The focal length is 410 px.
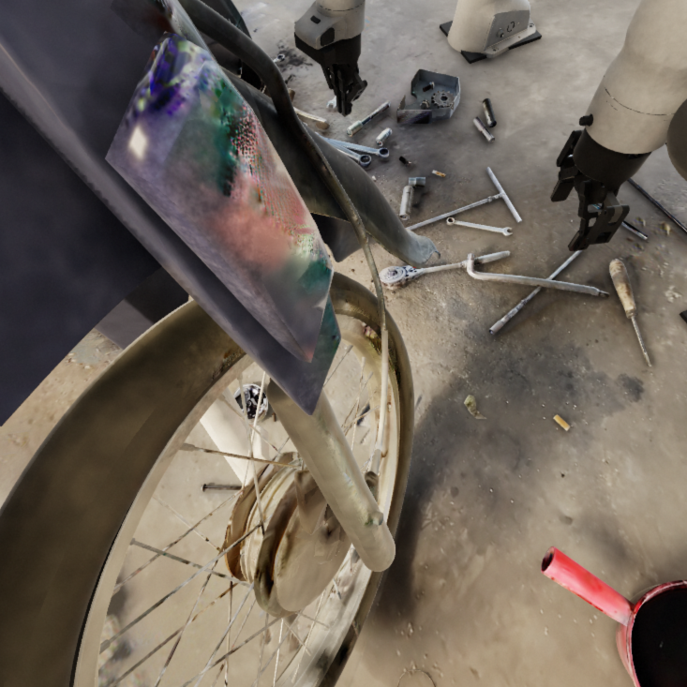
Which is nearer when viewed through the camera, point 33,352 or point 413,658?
point 33,352

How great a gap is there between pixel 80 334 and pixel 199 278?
5.3cm

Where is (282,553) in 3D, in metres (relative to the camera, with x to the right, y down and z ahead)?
(-0.050, 0.172, 0.339)

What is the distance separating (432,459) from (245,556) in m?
0.387

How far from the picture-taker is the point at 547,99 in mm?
957

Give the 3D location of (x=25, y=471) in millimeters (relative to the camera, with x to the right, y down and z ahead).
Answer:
(-168, 68, 219)

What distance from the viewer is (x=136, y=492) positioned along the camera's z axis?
0.236 m

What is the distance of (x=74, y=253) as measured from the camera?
16.0 cm

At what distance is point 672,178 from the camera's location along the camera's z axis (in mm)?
836

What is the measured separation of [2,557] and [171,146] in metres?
0.209

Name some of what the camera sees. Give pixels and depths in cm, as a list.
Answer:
- screwdriver [626,301]: 72.0 cm
- grey metal cover [407,113]: 94.7 cm
- motorcycle [144,82]: 12.9 cm

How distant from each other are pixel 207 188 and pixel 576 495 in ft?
2.296

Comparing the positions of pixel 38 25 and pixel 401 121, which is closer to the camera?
pixel 38 25

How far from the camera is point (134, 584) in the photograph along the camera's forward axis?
64.7 centimetres

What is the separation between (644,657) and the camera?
1.623ft

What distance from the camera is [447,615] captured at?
58.8cm

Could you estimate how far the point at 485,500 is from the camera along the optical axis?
64.1 cm

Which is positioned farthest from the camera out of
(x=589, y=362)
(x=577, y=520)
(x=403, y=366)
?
(x=589, y=362)
